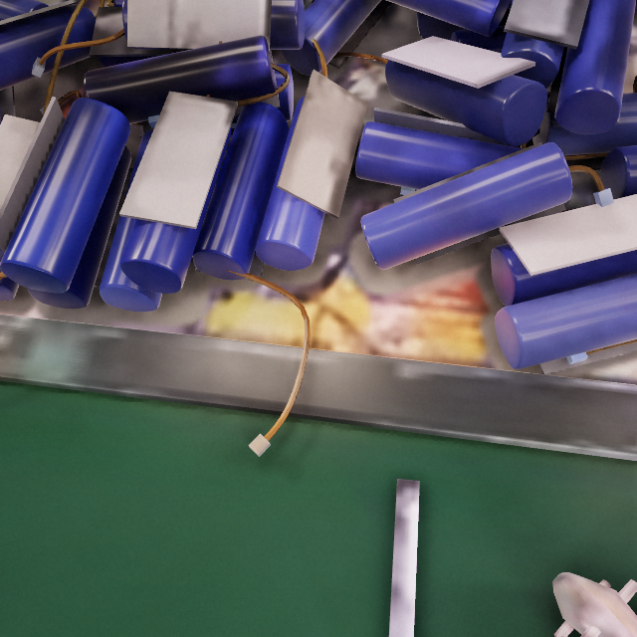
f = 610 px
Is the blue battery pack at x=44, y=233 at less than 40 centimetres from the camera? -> yes
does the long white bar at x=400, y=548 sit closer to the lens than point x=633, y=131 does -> yes
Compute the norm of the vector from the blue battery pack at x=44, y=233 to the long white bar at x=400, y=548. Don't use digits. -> fourteen centimetres
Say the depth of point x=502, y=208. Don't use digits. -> eighteen centimetres
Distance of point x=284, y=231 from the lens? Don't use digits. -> twenty centimetres
